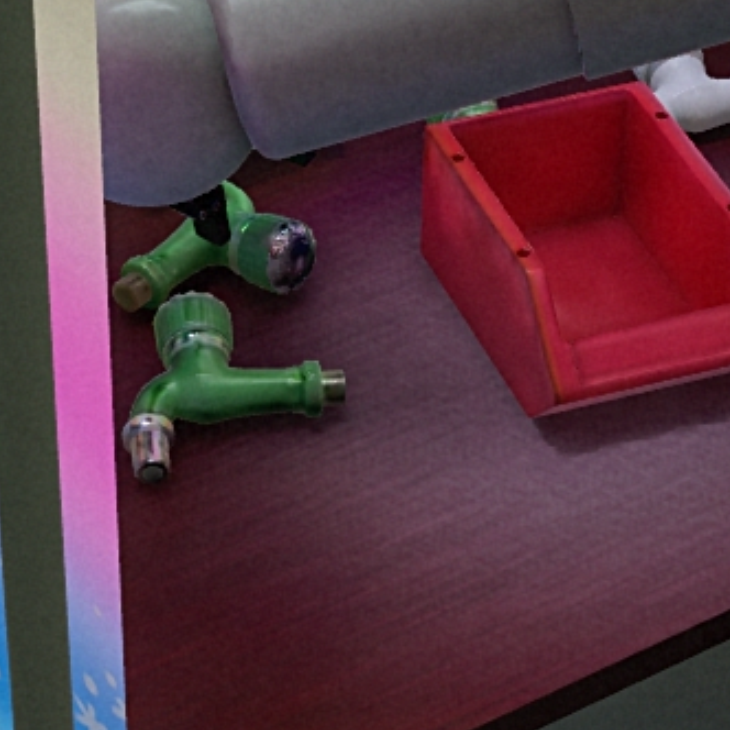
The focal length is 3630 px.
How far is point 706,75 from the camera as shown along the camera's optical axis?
1989mm

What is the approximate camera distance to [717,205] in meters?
1.800

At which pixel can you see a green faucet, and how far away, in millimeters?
(289, 256), 1848 millimeters

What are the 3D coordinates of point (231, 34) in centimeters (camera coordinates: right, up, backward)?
(-4.9, 12.1, -133.1)

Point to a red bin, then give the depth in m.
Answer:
[621, 209], 1.921 m

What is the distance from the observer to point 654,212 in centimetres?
187.9

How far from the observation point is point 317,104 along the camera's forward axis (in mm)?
1341

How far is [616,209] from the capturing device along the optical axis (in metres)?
1.924

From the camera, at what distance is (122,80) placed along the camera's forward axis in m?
1.335

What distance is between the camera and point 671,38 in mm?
1343

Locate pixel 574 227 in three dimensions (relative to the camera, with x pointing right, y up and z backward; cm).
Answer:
(11.1, 7.2, -191.7)

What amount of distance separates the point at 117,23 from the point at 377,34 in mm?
95

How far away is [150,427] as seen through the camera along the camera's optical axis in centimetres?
174.8
